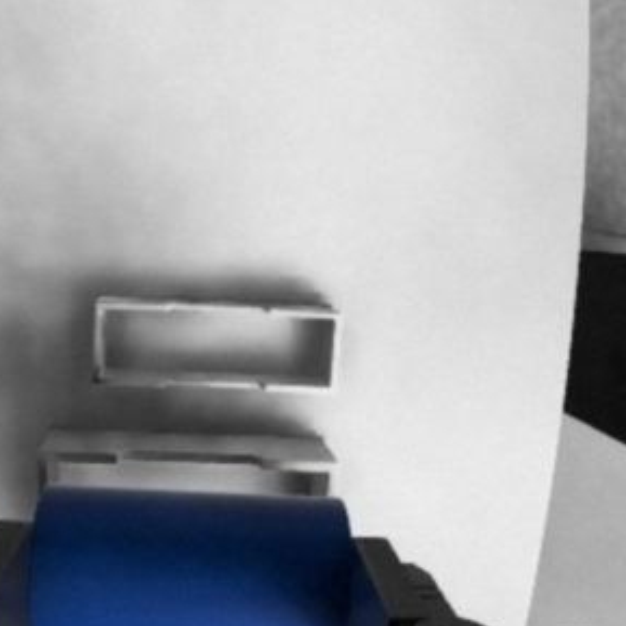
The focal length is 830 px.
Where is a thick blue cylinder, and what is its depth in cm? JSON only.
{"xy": [256, 605], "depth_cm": 14.5}
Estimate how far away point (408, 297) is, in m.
0.193
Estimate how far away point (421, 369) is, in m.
0.197
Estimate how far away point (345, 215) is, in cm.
18.8
